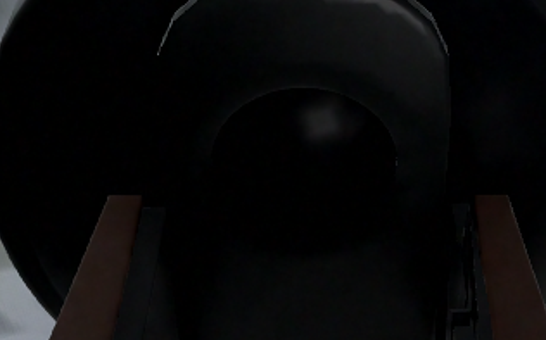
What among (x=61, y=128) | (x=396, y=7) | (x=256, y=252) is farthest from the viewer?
(x=61, y=128)

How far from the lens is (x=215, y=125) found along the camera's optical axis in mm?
141

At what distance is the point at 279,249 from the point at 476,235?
0.075ft

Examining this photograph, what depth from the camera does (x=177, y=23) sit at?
0.14m

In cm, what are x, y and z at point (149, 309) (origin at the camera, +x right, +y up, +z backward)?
(-1.3, -1.5, -14.2)

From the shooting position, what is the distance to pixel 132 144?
170mm

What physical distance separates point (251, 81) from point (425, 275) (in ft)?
0.11

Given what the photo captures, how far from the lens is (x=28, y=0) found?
0.17 metres

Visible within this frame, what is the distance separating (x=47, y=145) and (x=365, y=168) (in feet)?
0.15

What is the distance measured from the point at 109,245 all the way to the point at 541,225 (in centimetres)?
6.1

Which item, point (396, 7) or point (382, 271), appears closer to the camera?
point (396, 7)

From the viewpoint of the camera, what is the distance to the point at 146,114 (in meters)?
0.17

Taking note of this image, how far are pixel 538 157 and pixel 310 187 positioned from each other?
3.7cm

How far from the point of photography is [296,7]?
133mm

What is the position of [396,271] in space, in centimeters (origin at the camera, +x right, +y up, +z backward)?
(1.4, -1.2, -15.5)

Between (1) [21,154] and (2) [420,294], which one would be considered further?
(1) [21,154]

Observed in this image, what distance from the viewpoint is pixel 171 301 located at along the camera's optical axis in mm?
161

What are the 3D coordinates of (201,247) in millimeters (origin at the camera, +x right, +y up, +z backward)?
(-8, -9, -153)

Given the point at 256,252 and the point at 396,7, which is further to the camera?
the point at 256,252

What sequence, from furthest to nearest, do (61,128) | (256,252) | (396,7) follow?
(61,128)
(256,252)
(396,7)

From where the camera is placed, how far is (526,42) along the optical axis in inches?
6.59

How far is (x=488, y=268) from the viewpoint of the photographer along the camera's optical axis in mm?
144
